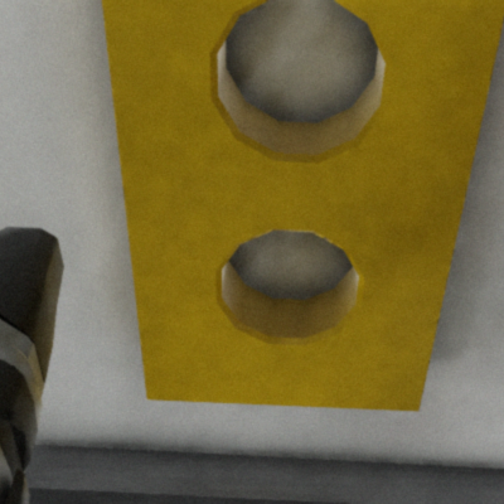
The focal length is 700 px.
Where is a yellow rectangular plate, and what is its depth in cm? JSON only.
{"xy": [379, 332], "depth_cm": 13.7}
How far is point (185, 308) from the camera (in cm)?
13.3
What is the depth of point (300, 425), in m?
0.174
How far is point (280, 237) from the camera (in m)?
0.141
